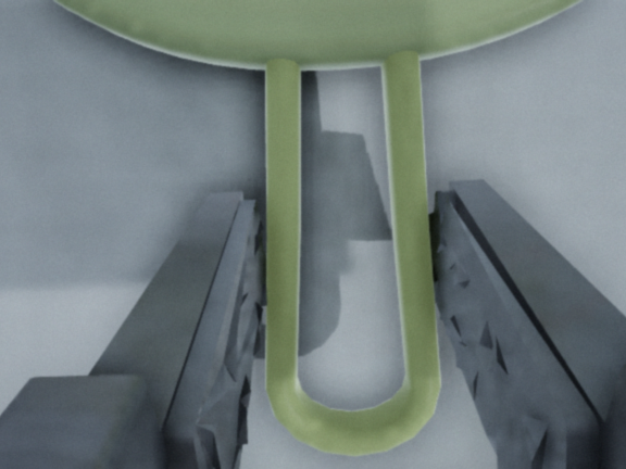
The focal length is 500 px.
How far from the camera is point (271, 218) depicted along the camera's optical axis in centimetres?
6.3

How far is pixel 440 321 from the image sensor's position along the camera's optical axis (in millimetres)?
86

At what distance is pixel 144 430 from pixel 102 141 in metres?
0.064

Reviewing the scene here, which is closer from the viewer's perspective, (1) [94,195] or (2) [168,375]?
(2) [168,375]

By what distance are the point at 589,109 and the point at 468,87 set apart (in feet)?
0.062

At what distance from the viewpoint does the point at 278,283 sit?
0.064m

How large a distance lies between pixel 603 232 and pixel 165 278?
7.1cm

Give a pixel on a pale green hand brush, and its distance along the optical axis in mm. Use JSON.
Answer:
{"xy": [195, 33], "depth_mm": 58}

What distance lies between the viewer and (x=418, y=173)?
61 millimetres

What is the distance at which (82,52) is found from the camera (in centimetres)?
8.0

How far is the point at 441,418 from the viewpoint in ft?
0.290

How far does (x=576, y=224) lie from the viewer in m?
0.082

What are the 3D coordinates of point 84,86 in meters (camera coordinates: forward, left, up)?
(0.080, 0.037, 0.024)

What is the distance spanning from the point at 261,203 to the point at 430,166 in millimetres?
28

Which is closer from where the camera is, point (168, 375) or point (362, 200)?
point (168, 375)

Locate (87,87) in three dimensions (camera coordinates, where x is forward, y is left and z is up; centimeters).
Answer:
(8.0, 3.7, 2.4)

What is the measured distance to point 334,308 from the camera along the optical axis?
0.281 ft
